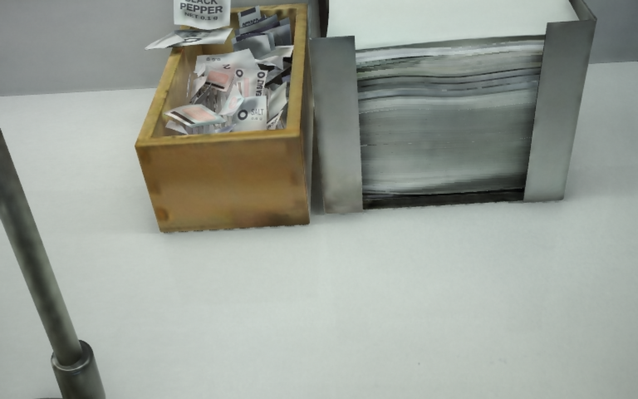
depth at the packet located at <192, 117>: 37.5 centimeters
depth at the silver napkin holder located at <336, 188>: 38.6 centimeters
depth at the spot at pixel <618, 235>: 36.5 centimeters
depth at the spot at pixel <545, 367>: 30.2 centimeters
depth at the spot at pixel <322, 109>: 35.2 centimeters
